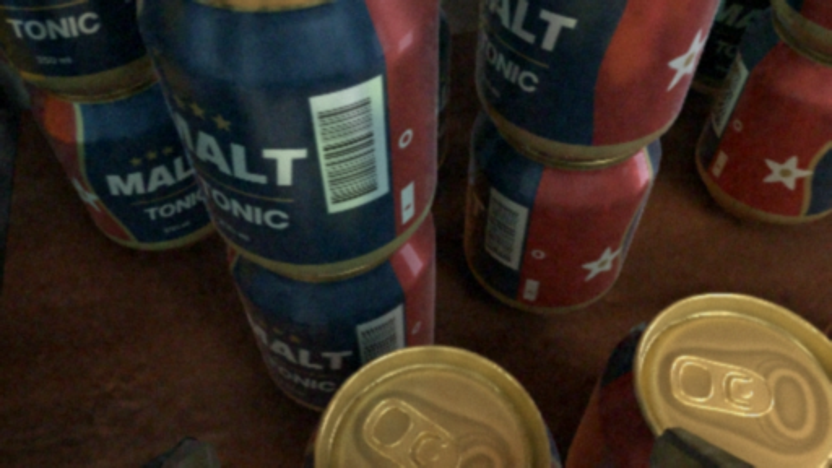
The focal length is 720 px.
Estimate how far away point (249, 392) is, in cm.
27.3
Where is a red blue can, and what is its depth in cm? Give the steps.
Pixel: (571, 242)
Edge pixels: (466, 202), (633, 232)
Size in the image = √((633 - 466)² + (232 - 202)²) = 170 px
Actual size ≈ 6.0 cm
Depth = focal length × actual size / size in the image = 720 × 6.0 / 170 = 25.4 cm
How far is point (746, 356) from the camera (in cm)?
18.2
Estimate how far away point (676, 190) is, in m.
0.333
